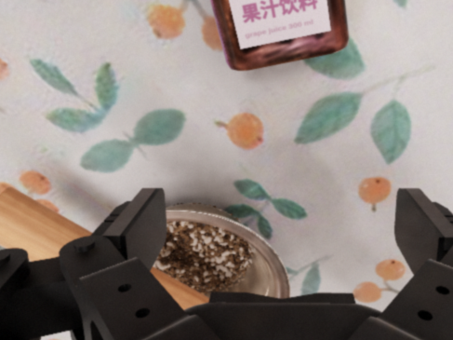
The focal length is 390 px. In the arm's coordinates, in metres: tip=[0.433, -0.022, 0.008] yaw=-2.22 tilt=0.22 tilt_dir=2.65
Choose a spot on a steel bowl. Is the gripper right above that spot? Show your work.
Steel bowl: pixel (270, 269)
Spot straight below the gripper: (273, 102)
Gap right in the picture ≈ -0.003 m
Gap up in the picture ≈ -0.097 m
Picture right, in the arm's axes = (cos(yaw), sin(yaw)) = (cos(-2.22), sin(-2.22)) = (-0.605, -0.797)
Picture up, in the arm's axes = (-sin(yaw), cos(yaw)) = (0.797, -0.605)
Move = gap right · picture right + gap up · picture up = -0.003 · (-0.605, -0.797) + (-0.097) · (0.797, -0.605) = (-0.075, 0.061) m
Target = tip + move = (0.433, -0.022) + (-0.075, 0.061) = (0.358, 0.039) m
Length of the move = √((-0.075)² + 0.061²) = 0.097 m
Lined up (within 0.02 m)? 0.097 ≥ 0.02, so no
